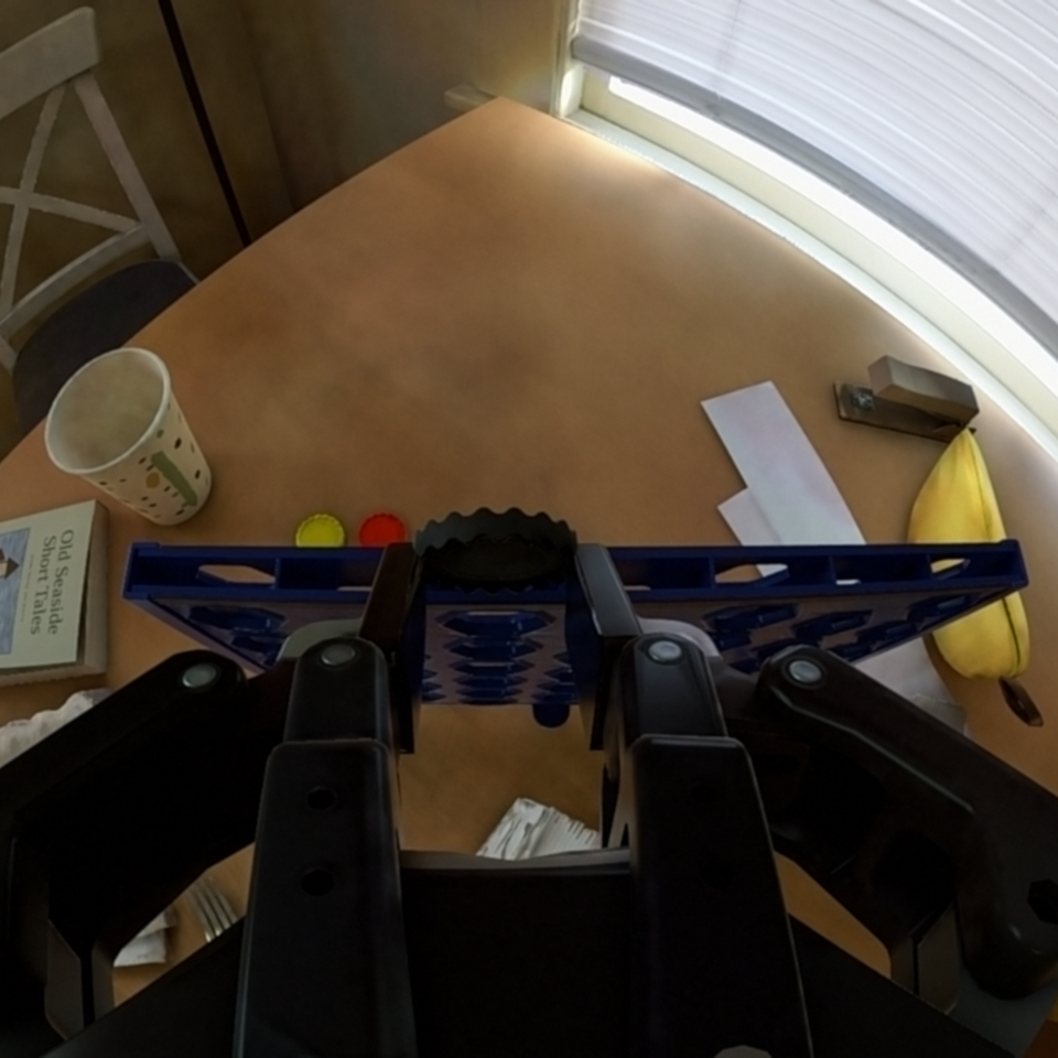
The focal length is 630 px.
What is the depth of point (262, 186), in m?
1.214
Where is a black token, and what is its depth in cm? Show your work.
Location: (496, 563)
Edges: (415, 551), (577, 551)
Apparent size = 577 - 415 = 162 px
True size ≈ 2.9 cm
Distance = focal length * true size / apparent size = 630 * 2.9 / 162 = 11.3 cm
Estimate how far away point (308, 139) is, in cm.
105.4
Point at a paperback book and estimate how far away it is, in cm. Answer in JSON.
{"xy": [45, 584], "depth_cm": 36.4}
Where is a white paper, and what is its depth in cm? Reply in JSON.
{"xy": [792, 478], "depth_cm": 42.5}
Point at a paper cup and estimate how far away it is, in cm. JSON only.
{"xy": [103, 413], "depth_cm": 36.8}
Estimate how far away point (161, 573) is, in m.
0.159
